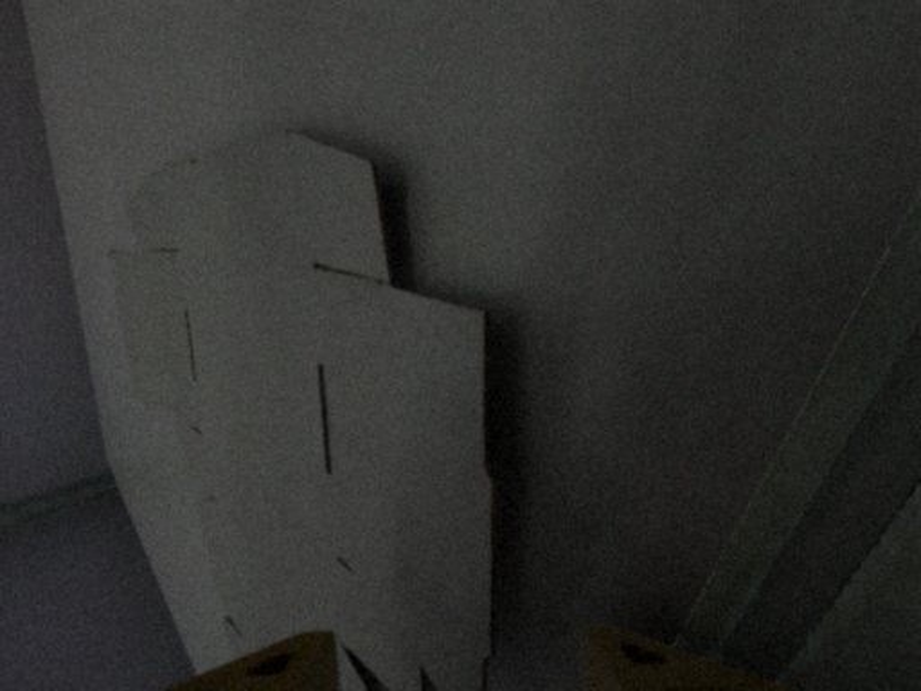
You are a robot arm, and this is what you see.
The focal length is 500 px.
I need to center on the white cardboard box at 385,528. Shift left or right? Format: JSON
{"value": "left"}
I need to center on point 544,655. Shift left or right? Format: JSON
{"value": "right"}
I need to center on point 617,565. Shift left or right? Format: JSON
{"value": "right"}
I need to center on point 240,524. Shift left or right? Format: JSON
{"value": "left"}
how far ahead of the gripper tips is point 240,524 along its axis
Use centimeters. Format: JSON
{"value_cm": 15.3}
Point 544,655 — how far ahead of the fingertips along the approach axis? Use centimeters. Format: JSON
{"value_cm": 2.0}
